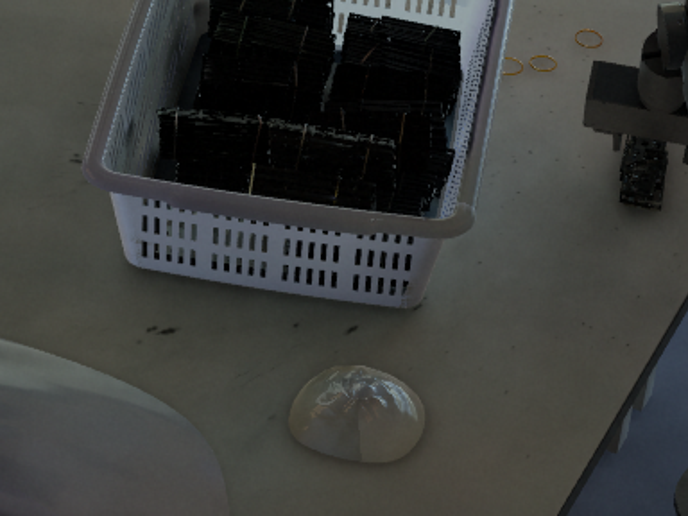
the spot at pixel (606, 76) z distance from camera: 3.00 m.
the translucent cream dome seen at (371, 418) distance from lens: 2.80 m.
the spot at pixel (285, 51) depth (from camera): 3.12 m.
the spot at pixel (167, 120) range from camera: 3.01 m.
